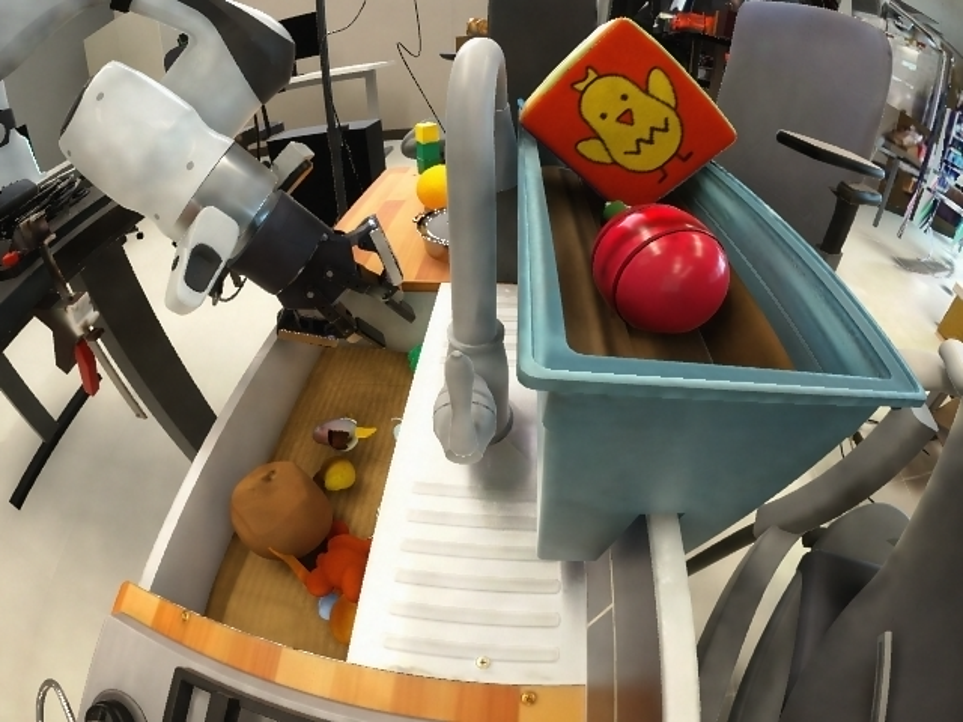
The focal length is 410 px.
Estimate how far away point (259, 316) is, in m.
1.331
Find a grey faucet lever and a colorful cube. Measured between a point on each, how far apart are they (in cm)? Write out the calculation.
Grey faucet lever: at (465, 399), depth ~ 17.5 cm
Colorful cube: at (614, 137), depth ~ 16.7 cm
Offset across the image ~ 13.9 cm
Depth offset = 17.5 - 16.7 = 0.8 cm
Total distance = sqrt(offset across the image**2 + depth offset**2) = sqrt(13.9**2 + 0.8**2) = 13.9 cm
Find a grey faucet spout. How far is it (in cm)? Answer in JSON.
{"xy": [468, 121], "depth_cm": 13.8}
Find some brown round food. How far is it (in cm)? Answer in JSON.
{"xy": [268, 506], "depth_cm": 25.9}
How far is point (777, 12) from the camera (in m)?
0.494
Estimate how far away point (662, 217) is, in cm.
12.3
